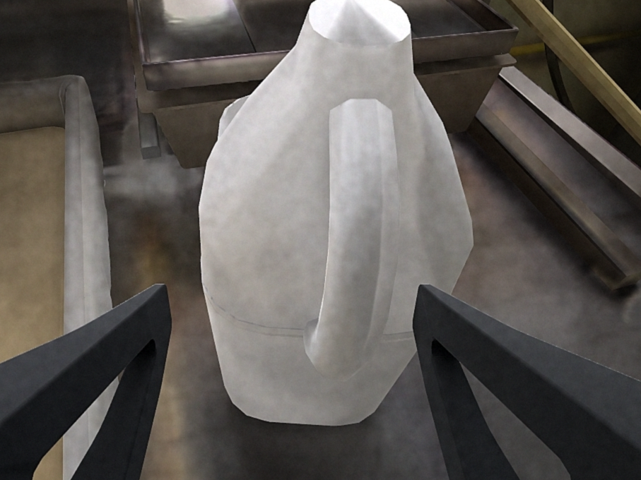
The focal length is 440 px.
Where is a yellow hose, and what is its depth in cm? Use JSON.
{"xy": [613, 94], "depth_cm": 42.0}
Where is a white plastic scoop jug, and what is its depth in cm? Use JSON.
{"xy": [298, 320], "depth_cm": 17.9}
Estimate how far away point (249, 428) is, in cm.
29.4
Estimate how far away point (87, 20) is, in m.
0.67
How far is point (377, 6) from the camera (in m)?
0.16
